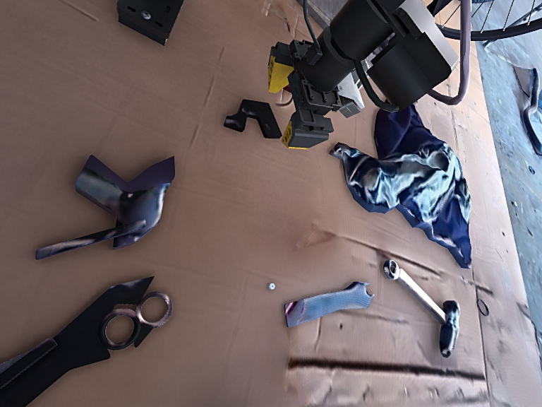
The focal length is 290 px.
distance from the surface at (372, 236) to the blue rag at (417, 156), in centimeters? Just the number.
22.0
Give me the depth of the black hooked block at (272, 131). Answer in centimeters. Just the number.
46.6
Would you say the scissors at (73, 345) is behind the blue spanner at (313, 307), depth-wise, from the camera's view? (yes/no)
no
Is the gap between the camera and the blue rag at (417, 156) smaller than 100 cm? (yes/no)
yes
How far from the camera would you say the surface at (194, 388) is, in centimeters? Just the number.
30.8
